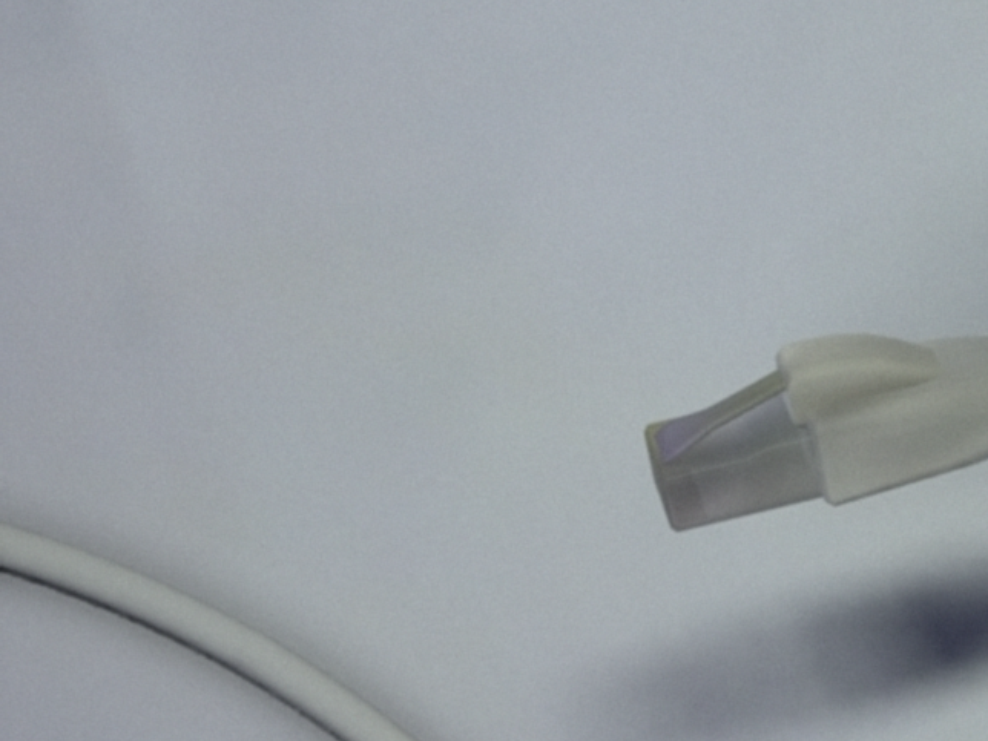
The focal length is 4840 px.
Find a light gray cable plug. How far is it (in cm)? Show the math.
Position in the image: (970, 408)
Endpoints: (859, 333), (892, 489)
Apparent size = √((892 - 859)² + (489 - 333)²) = 159 px
Actual size ≈ 1.5 cm
Depth = focal length × actual size / apparent size = 4840 × 1.5 / 159 = 45.7 cm
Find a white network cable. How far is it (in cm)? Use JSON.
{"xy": [250, 646], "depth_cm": 53.3}
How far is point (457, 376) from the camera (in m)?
0.555
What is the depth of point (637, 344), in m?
0.556
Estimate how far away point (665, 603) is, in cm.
53.9
